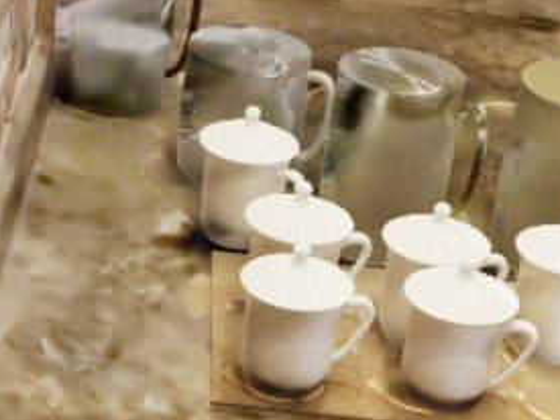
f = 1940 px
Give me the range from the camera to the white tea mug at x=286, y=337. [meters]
1.61 meters
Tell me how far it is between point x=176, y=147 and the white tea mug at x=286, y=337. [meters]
0.52 meters
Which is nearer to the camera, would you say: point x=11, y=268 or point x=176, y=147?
Point x=11, y=268
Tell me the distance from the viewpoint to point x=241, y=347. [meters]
1.72 meters
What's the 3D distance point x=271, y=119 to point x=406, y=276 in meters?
0.32 meters
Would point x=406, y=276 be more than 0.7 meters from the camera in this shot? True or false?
True
